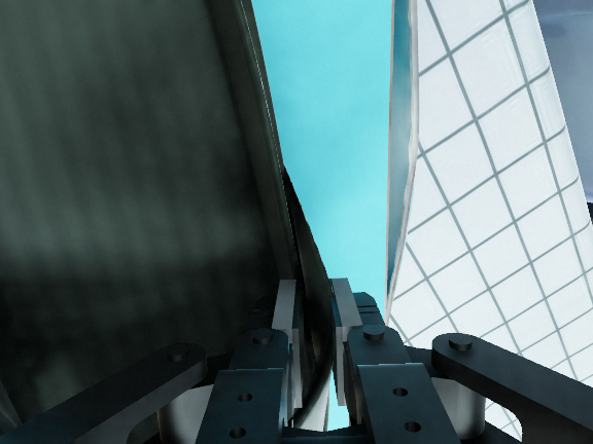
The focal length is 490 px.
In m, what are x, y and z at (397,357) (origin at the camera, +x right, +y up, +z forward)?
(0.021, -0.028, 0.103)

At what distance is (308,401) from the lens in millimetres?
126

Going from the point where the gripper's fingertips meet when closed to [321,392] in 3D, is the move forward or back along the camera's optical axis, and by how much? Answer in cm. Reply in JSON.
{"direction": "back", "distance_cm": 2.3}

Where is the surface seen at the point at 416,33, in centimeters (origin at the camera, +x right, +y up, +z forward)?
(4.0, 6.4, 16.6)

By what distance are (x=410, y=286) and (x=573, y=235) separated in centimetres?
13.8

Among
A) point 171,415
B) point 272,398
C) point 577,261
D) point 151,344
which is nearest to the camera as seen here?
point 272,398

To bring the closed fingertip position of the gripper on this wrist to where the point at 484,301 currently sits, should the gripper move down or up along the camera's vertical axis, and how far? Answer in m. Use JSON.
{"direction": "down", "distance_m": 0.035}

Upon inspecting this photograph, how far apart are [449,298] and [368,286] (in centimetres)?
19.2

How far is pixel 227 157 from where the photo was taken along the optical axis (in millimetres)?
142

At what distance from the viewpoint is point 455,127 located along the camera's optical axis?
1.002ft

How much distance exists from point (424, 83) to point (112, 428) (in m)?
0.254

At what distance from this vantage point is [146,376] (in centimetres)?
10.0

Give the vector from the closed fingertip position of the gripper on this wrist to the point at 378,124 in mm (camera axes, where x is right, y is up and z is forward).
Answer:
(24, 64, 26)

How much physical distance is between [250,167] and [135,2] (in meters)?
0.051

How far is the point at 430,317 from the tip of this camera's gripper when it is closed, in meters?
0.259

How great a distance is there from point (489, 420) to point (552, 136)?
29.2 centimetres

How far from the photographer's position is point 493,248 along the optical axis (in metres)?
0.366

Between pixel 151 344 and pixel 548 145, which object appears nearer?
pixel 151 344

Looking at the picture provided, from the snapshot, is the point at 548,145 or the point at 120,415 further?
the point at 548,145

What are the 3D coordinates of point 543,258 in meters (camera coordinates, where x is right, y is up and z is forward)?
(0.193, -0.029, 0.385)

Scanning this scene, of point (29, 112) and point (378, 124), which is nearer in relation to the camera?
point (29, 112)

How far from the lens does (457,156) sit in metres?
0.317

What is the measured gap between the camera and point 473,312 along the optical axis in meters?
0.397

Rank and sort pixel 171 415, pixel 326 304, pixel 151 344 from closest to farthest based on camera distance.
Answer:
pixel 171 415 → pixel 326 304 → pixel 151 344

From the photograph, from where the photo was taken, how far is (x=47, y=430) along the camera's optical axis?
0.278ft

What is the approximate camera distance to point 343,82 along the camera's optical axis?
167mm

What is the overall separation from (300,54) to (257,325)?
8.7 cm
